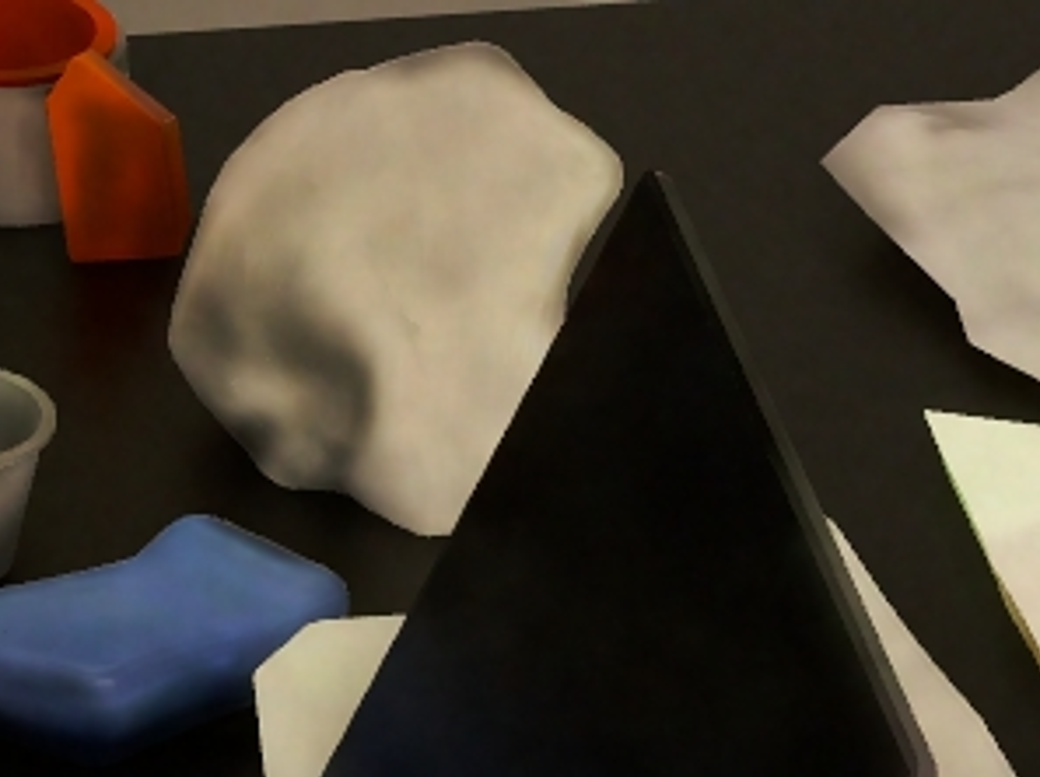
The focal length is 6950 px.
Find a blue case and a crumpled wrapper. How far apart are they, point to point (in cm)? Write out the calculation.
Blue case: at (190, 631), depth ~ 198.4 cm
Crumpled wrapper: at (323, 358), depth ~ 210.9 cm
Offset across the image ~ 9.1 cm
Depth offset = 210.9 - 198.4 = 12.5 cm
Straight-line distance = sqrt(offset across the image**2 + depth offset**2) = sqrt(9.1**2 + 12.5**2) = 15.5 cm
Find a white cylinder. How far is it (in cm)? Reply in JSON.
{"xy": [36, 99], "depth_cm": 225.8}
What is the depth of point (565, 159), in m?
2.118
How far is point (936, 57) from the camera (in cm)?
244.4
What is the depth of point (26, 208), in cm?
227.2
